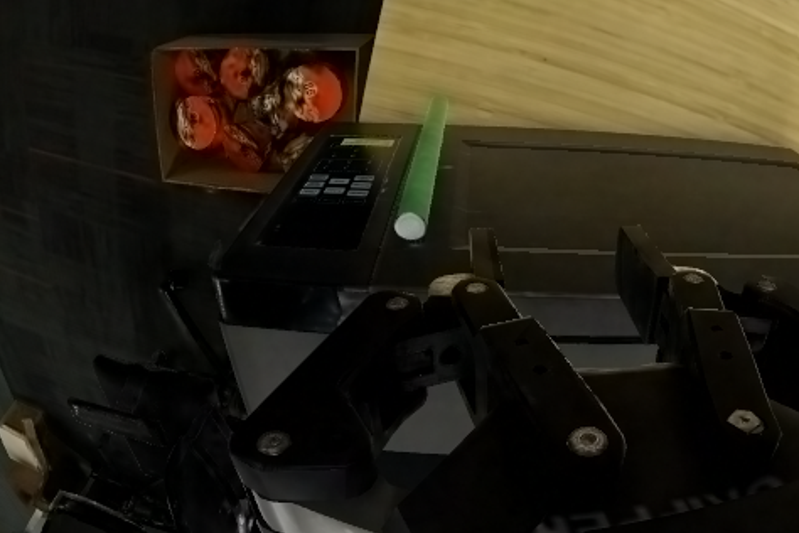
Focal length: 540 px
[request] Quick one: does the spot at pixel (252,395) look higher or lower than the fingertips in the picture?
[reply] Lower.
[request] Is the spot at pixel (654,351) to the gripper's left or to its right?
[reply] right
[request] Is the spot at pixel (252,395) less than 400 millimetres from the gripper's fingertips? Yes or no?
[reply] Yes.
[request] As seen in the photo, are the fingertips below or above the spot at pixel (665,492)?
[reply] Above.
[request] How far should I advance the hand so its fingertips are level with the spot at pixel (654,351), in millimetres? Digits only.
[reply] 51
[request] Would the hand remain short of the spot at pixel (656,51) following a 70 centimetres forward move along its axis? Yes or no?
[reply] No.
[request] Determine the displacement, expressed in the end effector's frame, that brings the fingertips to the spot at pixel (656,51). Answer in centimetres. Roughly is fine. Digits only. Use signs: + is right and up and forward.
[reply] (14, 5, 29)
